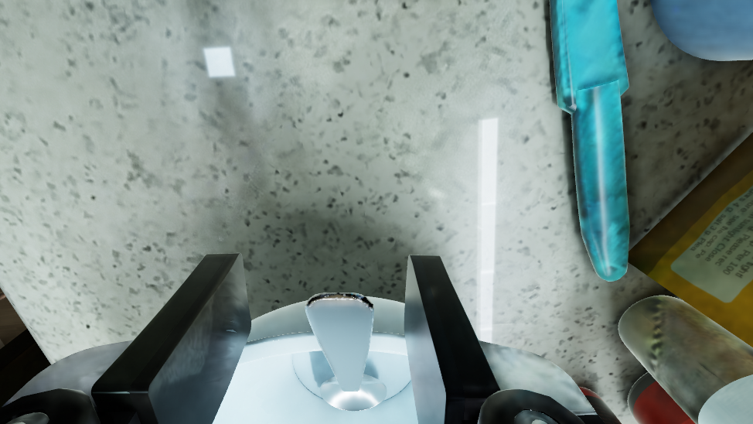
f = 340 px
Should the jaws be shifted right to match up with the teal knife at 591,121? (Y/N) Y.
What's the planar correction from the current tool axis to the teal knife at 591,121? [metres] Right 0.104 m, up 0.031 m.
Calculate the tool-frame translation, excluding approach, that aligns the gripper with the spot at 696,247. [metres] Right 0.153 m, down 0.020 m.
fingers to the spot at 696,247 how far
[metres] Approx. 0.167 m.
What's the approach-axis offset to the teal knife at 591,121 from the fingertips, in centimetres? Approx. 7.5 cm.
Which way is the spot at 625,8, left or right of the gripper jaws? Right.
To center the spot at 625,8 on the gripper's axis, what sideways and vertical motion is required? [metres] Right 0.113 m, up 0.072 m.
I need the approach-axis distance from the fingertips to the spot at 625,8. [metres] Approx. 0.087 m.
